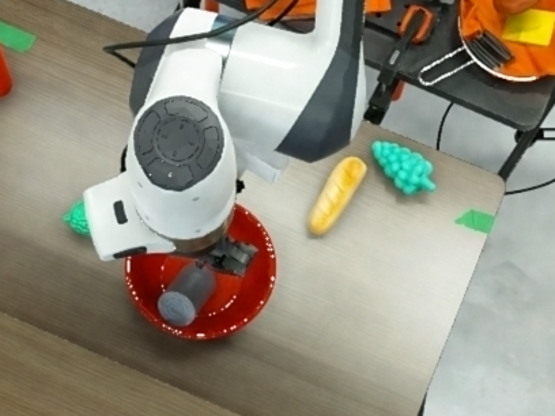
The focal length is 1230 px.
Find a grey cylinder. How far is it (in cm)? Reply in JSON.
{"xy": [189, 302], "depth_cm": 127.0}
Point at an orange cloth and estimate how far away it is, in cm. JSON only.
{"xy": [551, 60], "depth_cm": 139.8}
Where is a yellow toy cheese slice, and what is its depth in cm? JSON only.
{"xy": [542, 25], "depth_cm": 141.7}
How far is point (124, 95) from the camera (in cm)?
141.3
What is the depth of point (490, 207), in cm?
138.7
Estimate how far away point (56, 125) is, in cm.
140.0
